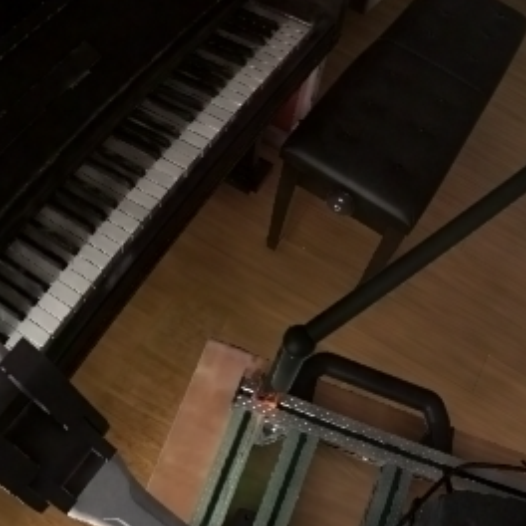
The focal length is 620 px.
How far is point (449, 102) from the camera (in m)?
1.473
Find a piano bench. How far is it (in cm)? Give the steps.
Pixel: (473, 40)
Edges: (328, 88), (452, 165)
Size in the image = √((452 - 328)² + (165 - 88)²) = 146 px
Actual size ≈ 34.4 cm
Depth = focal length · actual size / size in the image = 620 · 34.4 / 146 = 146.1 cm
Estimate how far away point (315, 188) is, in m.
1.434
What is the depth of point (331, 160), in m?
1.335
